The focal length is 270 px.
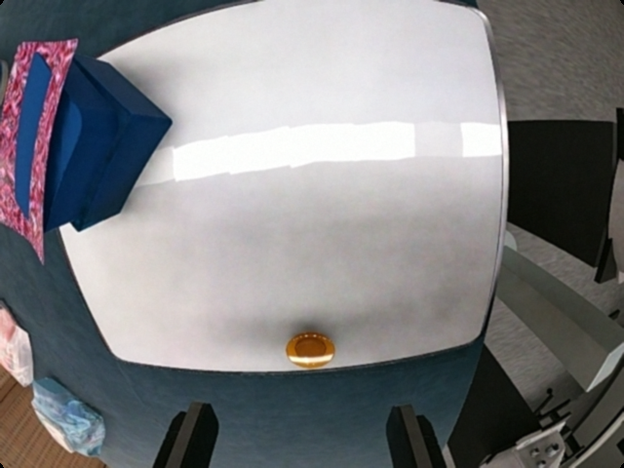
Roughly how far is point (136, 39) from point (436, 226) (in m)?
0.20

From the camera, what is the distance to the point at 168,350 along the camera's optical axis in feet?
0.53

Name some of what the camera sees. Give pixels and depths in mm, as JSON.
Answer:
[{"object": "pink patterned card", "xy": [14, 214], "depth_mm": 69}, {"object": "light blue wet wipes pack", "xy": [67, 409], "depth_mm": 191}]

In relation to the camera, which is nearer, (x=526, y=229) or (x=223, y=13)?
(x=223, y=13)

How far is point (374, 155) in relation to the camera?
12.2 cm

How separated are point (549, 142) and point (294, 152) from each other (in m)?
0.29

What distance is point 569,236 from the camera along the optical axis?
18.8 cm

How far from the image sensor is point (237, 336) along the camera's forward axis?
15.6 centimetres

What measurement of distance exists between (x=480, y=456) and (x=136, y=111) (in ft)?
2.00

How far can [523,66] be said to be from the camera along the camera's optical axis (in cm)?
67.6

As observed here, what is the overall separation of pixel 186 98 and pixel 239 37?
4.0cm

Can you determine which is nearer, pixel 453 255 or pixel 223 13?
pixel 223 13

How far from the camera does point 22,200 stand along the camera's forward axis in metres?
0.07

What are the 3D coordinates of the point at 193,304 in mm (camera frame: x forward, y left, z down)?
(149, 73, 43)

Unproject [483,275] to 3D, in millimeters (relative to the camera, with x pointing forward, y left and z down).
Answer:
(143, -108, 26)

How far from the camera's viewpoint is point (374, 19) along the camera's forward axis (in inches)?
3.90

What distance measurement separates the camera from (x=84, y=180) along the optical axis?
0.08m

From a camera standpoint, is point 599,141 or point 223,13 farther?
point 599,141
